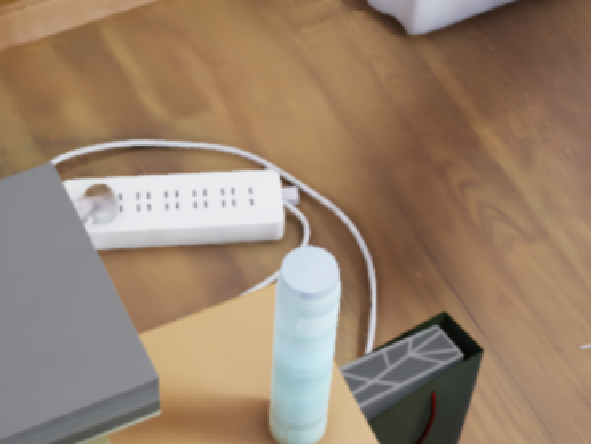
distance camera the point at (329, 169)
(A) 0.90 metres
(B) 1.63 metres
B
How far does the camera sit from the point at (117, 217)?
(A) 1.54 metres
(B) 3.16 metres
A
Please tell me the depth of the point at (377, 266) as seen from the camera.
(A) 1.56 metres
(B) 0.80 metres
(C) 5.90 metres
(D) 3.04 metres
A
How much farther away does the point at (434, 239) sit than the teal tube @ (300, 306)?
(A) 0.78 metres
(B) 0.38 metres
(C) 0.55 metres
A
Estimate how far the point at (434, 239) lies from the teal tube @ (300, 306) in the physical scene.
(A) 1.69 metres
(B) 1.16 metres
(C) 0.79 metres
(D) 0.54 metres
C
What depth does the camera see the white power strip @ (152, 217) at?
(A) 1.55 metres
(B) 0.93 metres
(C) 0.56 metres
A
